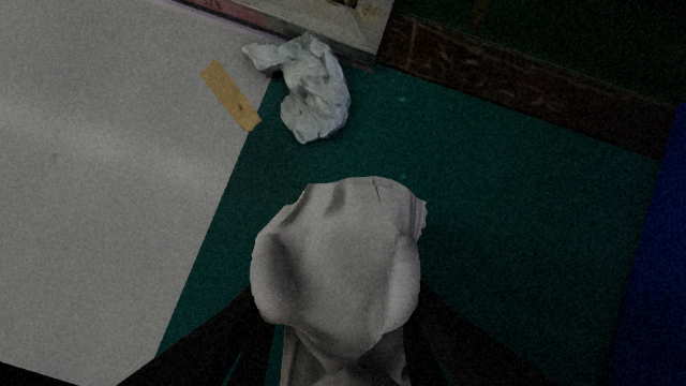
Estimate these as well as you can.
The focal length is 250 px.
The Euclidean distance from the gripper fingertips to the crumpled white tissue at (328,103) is 127 mm.
